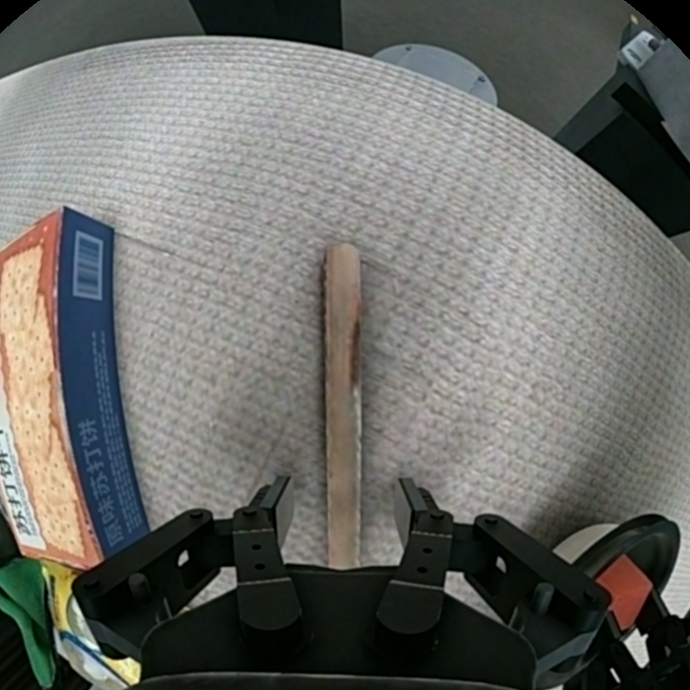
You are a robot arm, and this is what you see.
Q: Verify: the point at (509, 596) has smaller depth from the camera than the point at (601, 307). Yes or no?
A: Yes.
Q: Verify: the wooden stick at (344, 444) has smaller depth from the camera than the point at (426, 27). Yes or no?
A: Yes.
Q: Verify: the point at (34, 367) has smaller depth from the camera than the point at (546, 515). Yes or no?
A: Yes.
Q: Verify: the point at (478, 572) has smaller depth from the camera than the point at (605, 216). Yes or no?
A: Yes.
